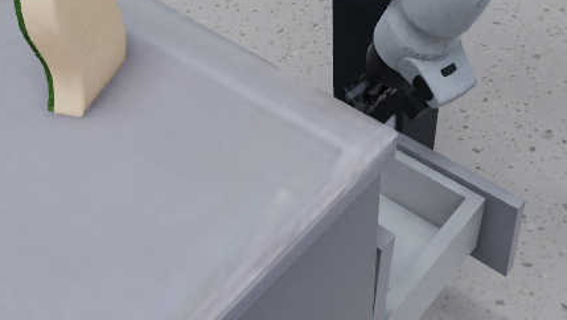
Would the sponge at pixel 52,5 be farther from the viewpoint than pixel 379,288? True or false?
Answer: false
Estimate the distance between the camera and pixel 481,113. Answer in millimeters. Just the number.
Answer: 1722
Tell me how much more distant pixel 391,314 is than pixel 346,210. Answer in millimeters. Just the number.
Answer: 349
In the actual world, the sponge at pixel 52,5 is how far from pixel 481,113 in millimeters? Just the number.
Answer: 1361
Depth to pixel 323,245, please. Answer in millimeters. Just the number.
Answer: 522
Depth estimate for pixel 106,25, please. Answer in millimeters. Just the number.
Answer: 554
How far away does pixel 516,220 sit from the point where this was shot in millimeters? Just the number.
Answer: 958
